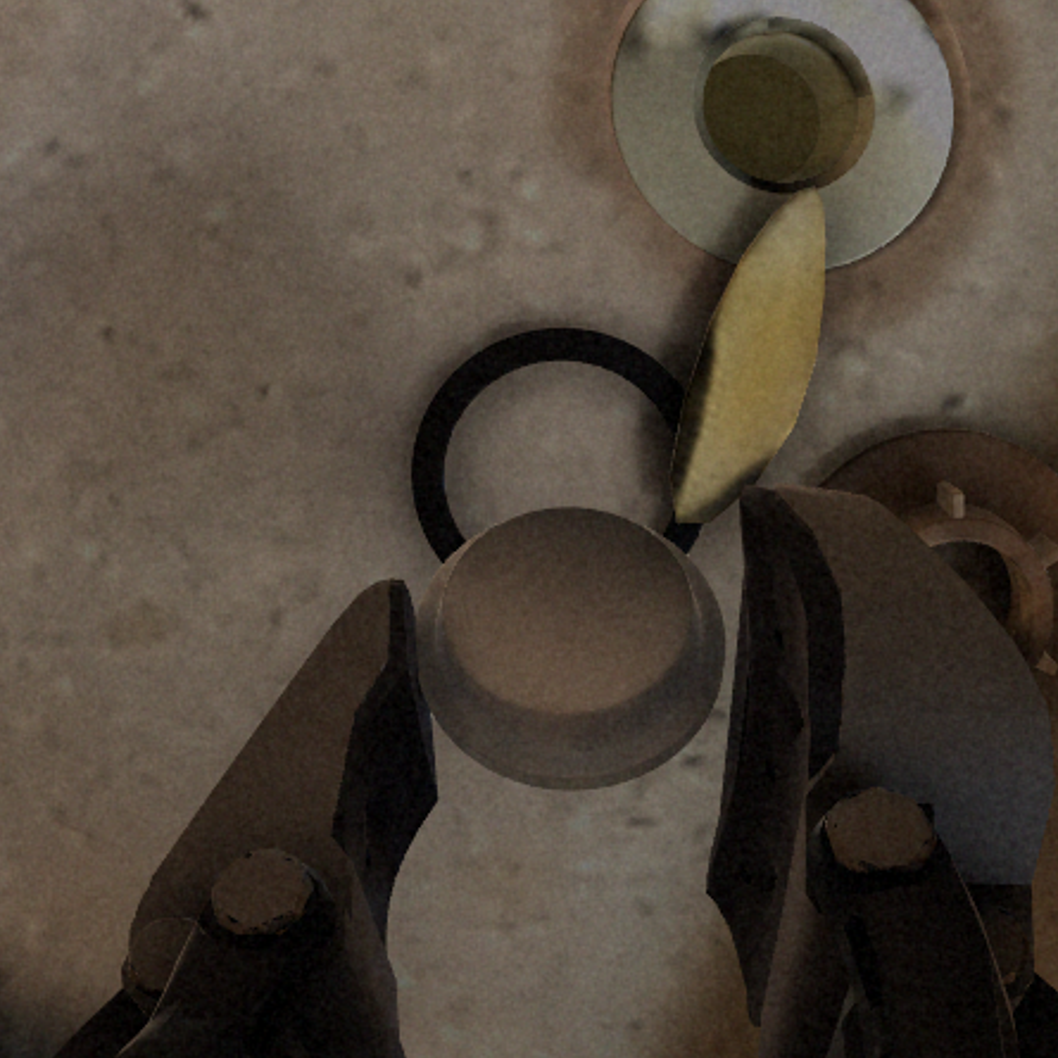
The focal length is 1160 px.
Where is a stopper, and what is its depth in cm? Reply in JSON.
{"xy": [509, 678], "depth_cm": 11.8}
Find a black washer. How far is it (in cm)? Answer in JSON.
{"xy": [438, 531], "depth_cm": 19.1}
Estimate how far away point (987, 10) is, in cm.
15.7
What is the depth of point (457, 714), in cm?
12.3
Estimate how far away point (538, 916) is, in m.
0.219
